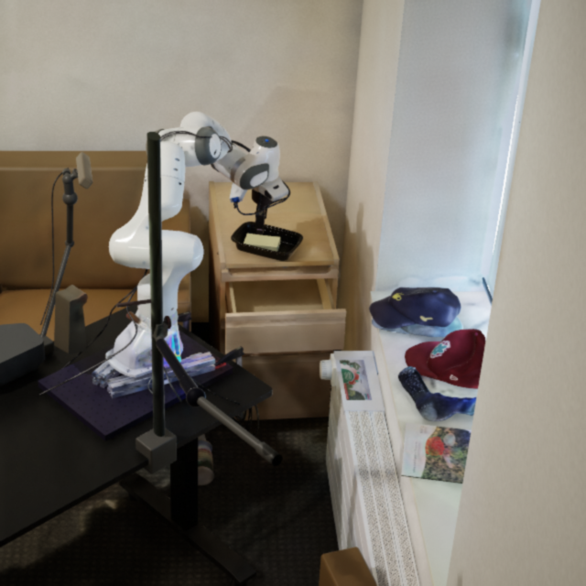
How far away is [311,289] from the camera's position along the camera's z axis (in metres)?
4.531

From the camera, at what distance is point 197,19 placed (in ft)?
14.432

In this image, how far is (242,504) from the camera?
14.419 ft

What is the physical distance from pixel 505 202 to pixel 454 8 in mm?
619

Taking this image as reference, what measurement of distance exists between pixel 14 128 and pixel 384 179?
55.91 inches

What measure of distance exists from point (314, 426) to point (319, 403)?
14.6 cm

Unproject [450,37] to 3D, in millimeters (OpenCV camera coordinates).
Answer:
(438, -712, 3656)

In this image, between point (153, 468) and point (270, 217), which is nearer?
point (153, 468)

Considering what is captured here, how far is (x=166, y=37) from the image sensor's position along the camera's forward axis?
4.427 metres

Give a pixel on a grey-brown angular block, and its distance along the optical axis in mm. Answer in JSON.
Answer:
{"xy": [70, 302], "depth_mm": 3559}

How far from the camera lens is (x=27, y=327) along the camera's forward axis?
12.329 feet

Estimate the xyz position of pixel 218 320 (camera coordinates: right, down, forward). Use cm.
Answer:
(-25.6, 9.3, 448.6)

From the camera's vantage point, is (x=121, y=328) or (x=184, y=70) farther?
(x=184, y=70)

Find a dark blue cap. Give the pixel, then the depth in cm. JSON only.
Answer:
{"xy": [431, 308], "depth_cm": 387.7}

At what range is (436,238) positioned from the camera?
13.171 feet

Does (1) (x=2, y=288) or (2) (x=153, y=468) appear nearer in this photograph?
(2) (x=153, y=468)

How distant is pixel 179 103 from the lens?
14.972 ft

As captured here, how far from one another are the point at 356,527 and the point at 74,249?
1612 millimetres

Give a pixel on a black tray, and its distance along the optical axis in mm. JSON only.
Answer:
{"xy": [291, 240], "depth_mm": 4394}

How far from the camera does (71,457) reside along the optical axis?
344.8cm
